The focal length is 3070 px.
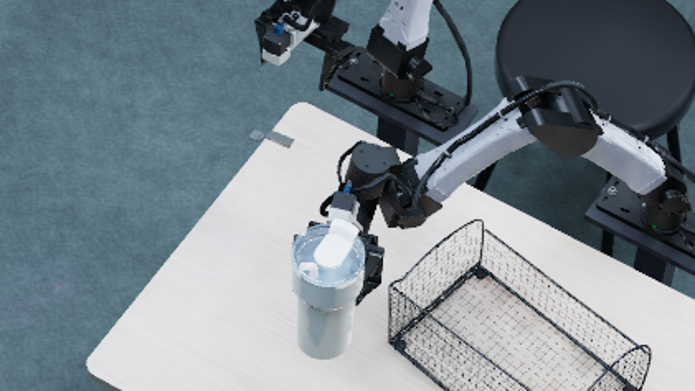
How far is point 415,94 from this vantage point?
4.75 metres

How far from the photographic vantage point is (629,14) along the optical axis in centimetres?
514.8

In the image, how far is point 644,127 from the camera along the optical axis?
197.46 inches

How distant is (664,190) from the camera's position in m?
4.53

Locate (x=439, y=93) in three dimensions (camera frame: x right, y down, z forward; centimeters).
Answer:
(14.4, -15.9, 477.4)

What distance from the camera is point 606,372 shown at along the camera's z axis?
4.31m

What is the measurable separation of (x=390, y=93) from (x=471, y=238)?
0.35 metres

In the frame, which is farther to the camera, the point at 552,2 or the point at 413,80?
the point at 552,2

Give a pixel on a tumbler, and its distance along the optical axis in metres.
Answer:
[319, 339], 4.266 metres

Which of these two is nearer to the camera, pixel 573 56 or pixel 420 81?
pixel 420 81

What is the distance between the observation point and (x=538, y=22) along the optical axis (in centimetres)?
512.7

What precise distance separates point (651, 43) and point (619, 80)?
0.10 m

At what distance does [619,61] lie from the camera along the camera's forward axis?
16.682 feet

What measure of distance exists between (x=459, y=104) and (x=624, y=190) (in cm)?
29.4

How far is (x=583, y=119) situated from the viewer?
433.2 centimetres

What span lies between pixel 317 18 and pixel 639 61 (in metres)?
0.91

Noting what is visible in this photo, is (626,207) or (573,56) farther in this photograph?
(573,56)

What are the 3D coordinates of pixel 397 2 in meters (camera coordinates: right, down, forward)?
(0.074, -0.290, 4.605)
